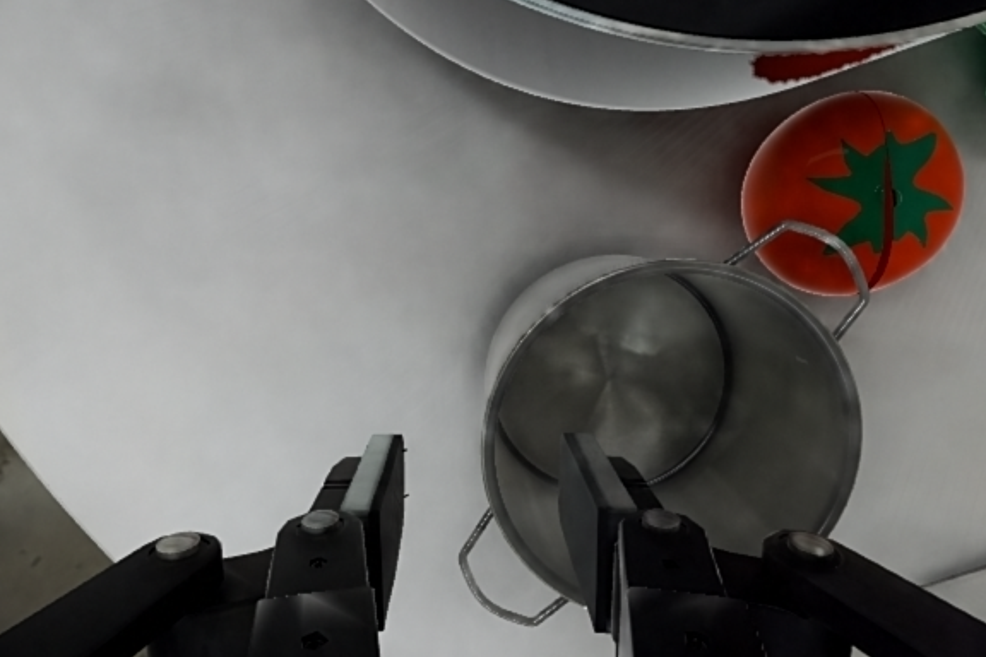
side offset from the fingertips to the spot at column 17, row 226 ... Left 15.8 centimeters.
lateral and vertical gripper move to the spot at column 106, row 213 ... Left 12.7 centimeters, up 5.6 centimeters.
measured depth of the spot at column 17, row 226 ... 20.8 centimeters.
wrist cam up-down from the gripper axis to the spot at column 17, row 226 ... Up 5.2 centimeters.
